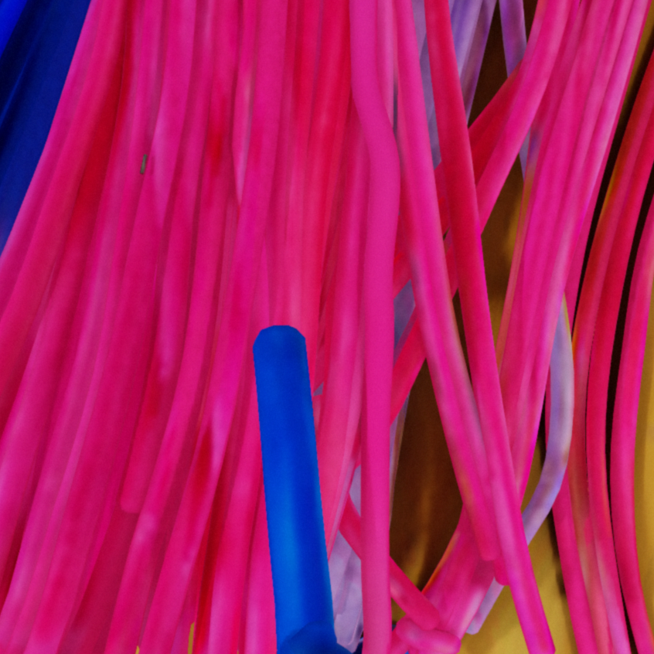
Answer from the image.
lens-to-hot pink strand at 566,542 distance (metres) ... 0.271
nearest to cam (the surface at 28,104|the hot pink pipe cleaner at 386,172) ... hot pink pipe cleaner at 386,172
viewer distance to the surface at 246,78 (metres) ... 0.201
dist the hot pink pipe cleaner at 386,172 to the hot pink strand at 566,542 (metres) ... 0.126
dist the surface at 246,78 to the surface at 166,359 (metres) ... 0.060
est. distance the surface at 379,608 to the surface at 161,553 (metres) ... 0.047
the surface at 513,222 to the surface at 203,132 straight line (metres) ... 0.116
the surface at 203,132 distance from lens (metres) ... 0.202
